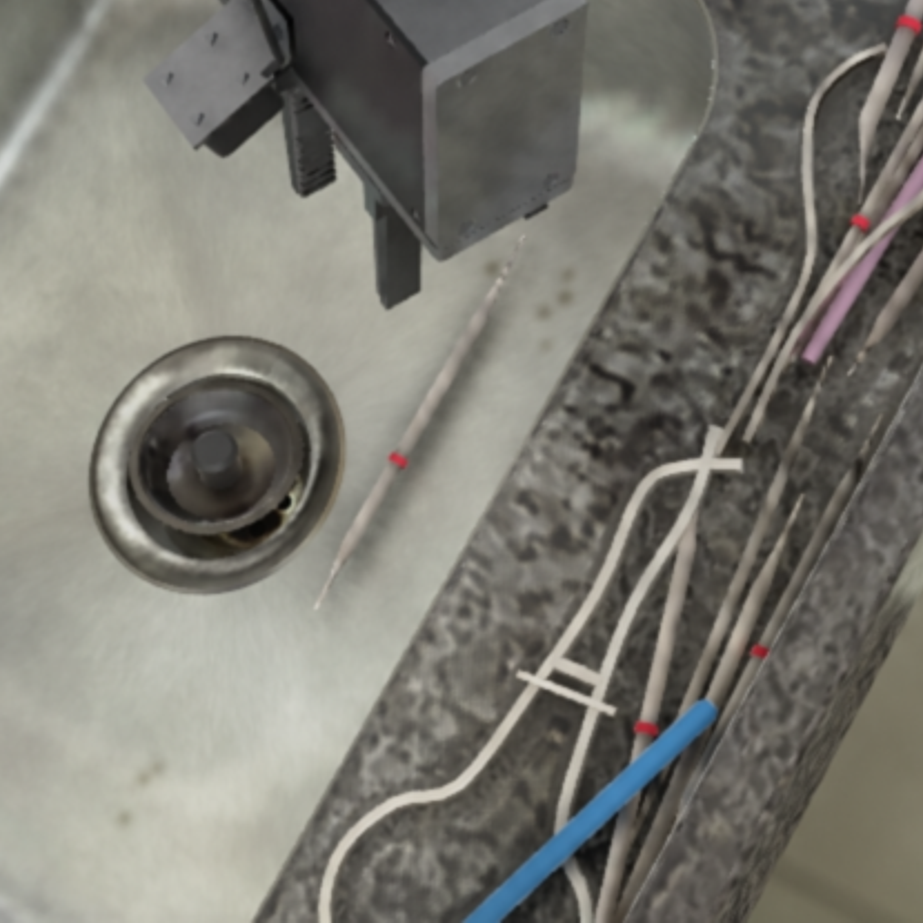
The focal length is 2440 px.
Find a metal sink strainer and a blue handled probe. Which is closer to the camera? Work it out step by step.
Metal sink strainer: pixel (187, 465), depth ≈ 90.3 cm
Blue handled probe: pixel (530, 870), depth ≈ 66.1 cm
Comparison: 66.1 < 90.3
Closer to the camera: blue handled probe
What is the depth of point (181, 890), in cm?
82.7
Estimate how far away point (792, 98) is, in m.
0.730
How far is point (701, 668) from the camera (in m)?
0.674
